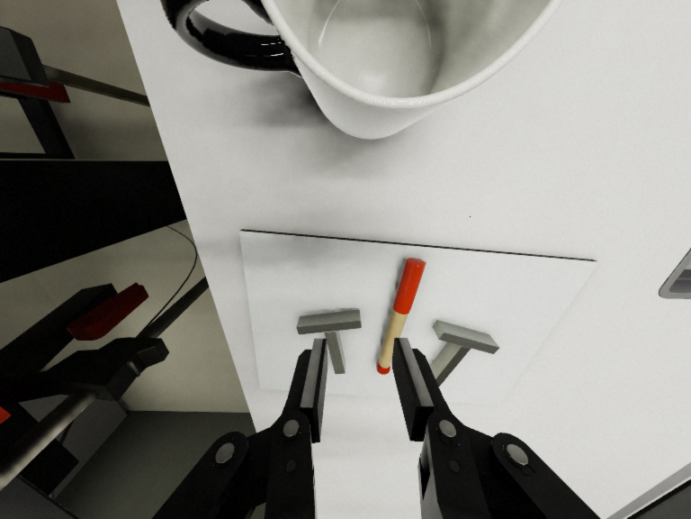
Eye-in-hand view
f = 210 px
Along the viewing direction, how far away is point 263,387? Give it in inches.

Maybe 10 in.

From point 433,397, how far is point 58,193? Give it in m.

Roughly 0.33 m in a straight line.

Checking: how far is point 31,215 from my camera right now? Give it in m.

It's 0.17 m away.

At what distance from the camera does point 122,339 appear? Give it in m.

0.18 m.

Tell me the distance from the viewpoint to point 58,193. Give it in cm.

Maybe 19 cm.

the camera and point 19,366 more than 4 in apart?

yes

